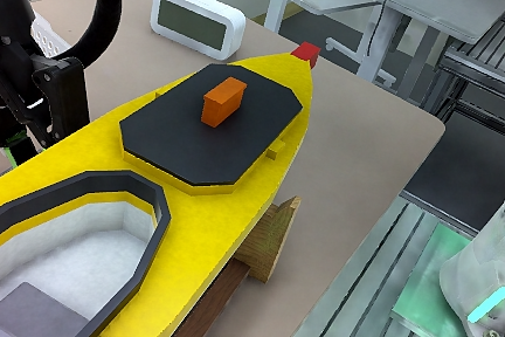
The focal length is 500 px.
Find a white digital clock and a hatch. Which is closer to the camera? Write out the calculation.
White digital clock: at (223, 38), depth ~ 73.5 cm
Hatch: at (244, 104), depth ~ 40.1 cm
Comparison: 40.1 < 73.5
Closer: hatch
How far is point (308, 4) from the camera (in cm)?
186.0
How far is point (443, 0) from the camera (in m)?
1.662
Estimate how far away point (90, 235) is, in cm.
32.9
